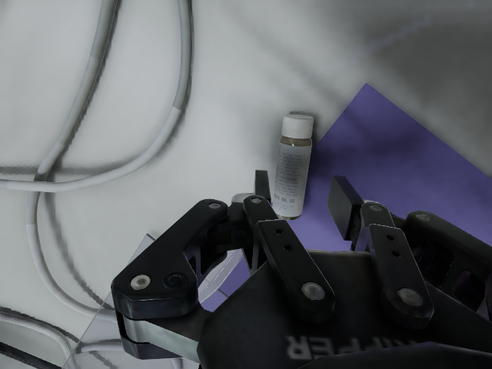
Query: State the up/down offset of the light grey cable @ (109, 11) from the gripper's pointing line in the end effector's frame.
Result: up by 0.098 m
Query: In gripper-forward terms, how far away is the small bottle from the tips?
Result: roughly 0.031 m
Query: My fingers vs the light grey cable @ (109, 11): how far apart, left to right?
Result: left by 0.118 m
